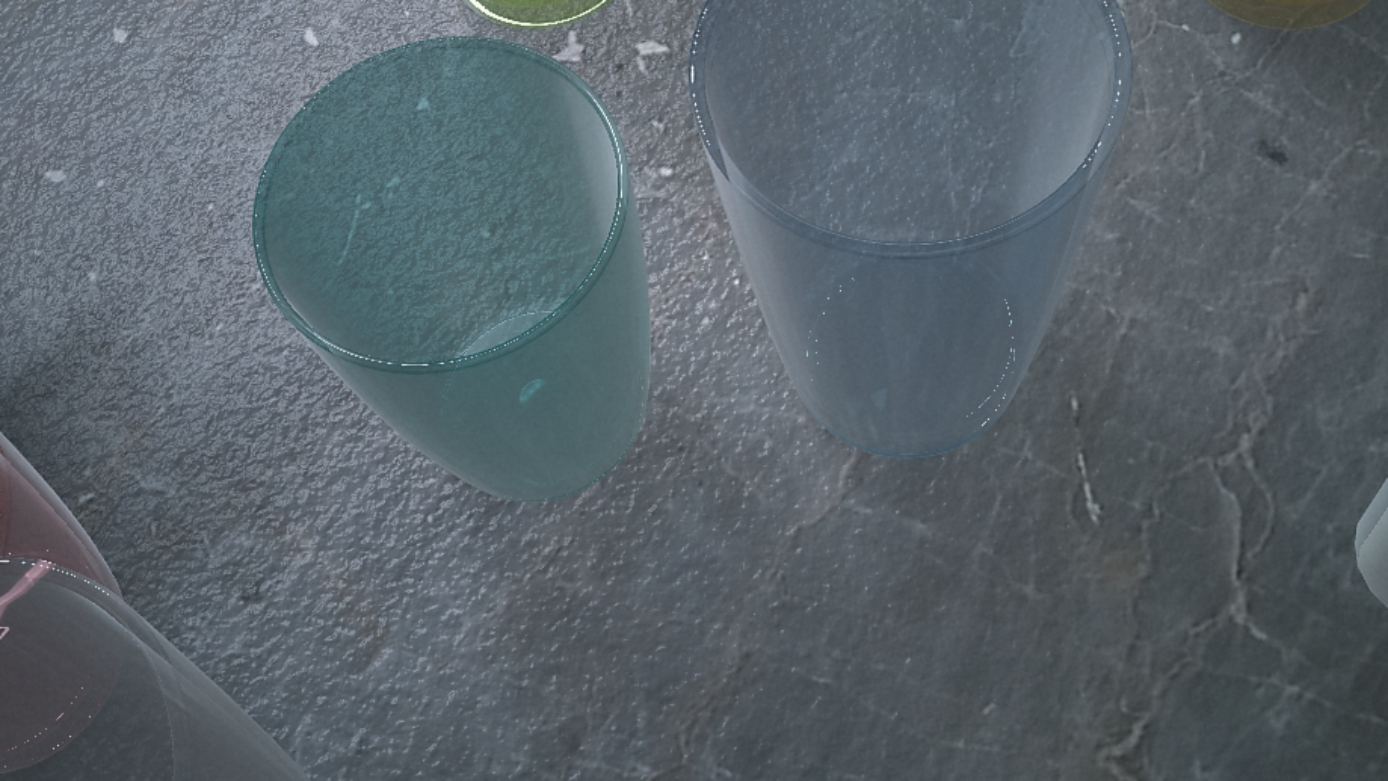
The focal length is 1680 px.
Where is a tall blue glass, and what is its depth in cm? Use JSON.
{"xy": [888, 246], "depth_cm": 30.4}
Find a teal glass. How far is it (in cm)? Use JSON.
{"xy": [496, 159], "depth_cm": 40.6}
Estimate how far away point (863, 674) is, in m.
0.408
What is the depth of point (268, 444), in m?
0.454
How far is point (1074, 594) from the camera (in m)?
0.411
